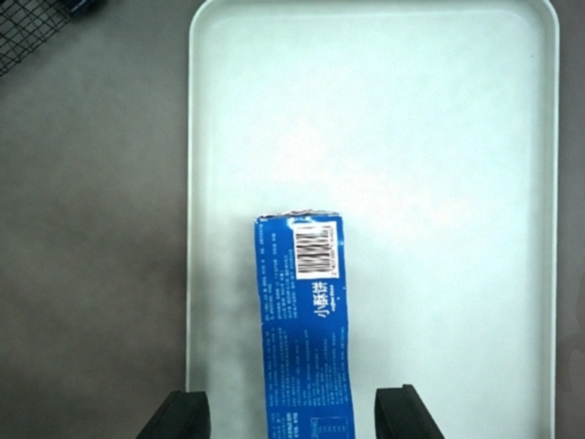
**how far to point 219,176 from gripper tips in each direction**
6.3 centimetres to the left, 11.2 centimetres up and 11.9 centimetres forward in the hand's frame.

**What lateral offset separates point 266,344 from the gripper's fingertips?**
1.9 centimetres to the left or so.

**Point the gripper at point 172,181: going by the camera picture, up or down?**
Up, in the camera frame.

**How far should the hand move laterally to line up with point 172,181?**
It's 10.1 centimetres to the left.

